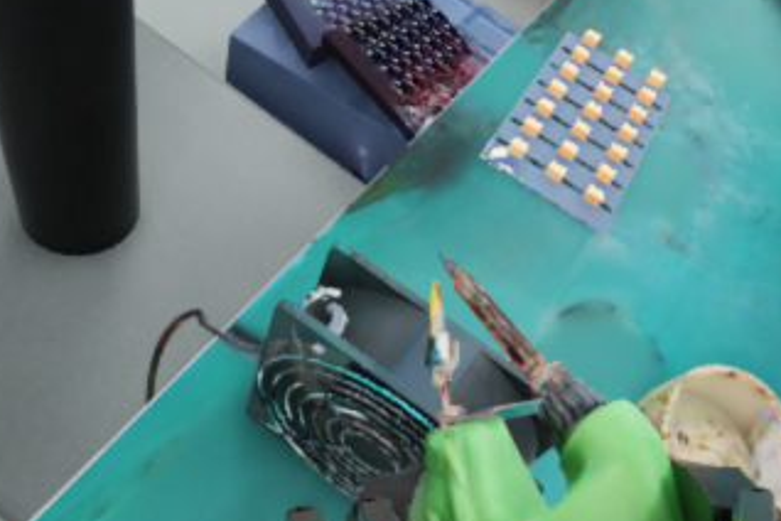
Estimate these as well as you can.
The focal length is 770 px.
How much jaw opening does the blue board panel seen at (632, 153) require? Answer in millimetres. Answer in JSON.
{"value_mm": 96}
